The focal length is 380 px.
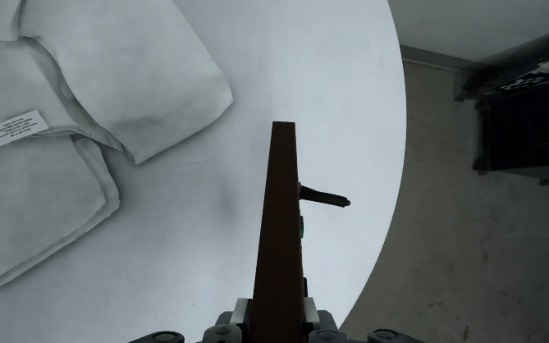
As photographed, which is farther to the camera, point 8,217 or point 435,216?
point 435,216

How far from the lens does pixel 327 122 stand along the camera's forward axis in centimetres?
51.0

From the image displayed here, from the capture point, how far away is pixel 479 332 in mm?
1500

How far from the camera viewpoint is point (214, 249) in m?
0.451

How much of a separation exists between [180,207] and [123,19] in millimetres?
205

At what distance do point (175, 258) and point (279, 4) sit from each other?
34.6cm

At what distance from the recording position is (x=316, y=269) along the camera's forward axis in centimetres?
49.1

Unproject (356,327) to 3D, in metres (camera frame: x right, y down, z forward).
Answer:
(0.285, 0.541, 1.326)

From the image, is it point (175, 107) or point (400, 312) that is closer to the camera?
point (175, 107)

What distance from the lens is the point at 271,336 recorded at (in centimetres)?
13.2

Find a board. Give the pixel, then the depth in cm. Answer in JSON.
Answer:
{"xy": [286, 297], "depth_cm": 14.9}

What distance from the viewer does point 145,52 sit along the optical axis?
14.77 inches

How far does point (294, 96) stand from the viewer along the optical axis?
497 millimetres

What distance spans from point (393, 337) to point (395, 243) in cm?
136.5

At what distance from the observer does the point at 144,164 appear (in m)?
0.433

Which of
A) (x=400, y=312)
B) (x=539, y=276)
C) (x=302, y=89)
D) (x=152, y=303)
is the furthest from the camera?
(x=539, y=276)

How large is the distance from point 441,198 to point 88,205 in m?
1.383

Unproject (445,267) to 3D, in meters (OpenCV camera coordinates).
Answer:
(0.662, 0.374, 1.467)
